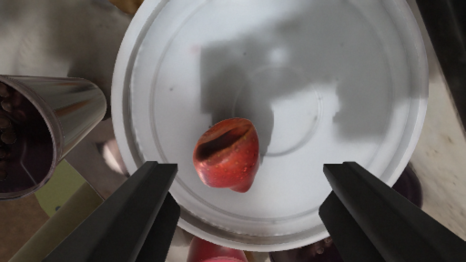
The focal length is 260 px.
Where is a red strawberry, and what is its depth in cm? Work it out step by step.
Position in the image: (231, 158)
Edges: (220, 188), (233, 118)
Size in the image = √((233 - 220)² + (188 - 118)²) = 71 px
True size ≈ 3.8 cm
Depth = focal length · true size / size in the image = 260 · 3.8 / 71 = 13.9 cm
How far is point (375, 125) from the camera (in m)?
0.17
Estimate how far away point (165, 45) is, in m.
0.14
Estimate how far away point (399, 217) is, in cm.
6.6
